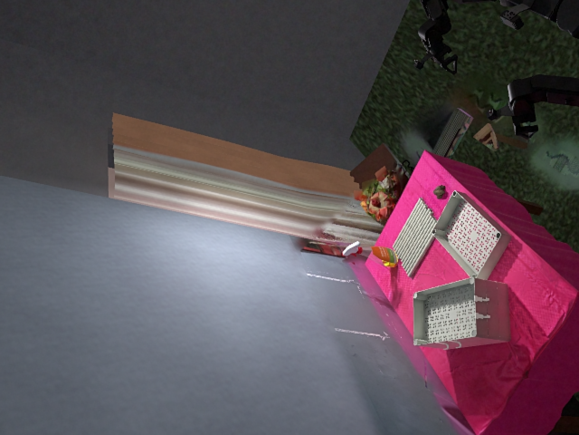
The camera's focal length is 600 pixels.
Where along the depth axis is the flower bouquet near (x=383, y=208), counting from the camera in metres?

3.13 m, roughly.

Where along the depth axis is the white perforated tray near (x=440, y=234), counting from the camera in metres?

2.57 m, roughly.

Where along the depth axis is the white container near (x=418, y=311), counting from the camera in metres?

2.43 m, roughly.

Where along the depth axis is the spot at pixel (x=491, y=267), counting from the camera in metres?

2.27 m, roughly.

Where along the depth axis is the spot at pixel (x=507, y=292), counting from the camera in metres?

2.18 m, roughly.

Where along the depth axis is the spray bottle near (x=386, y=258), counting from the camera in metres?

2.82 m, roughly.

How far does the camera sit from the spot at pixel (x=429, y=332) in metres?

Approximately 2.38 m.

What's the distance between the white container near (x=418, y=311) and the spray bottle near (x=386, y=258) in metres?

It comes to 0.44 m.

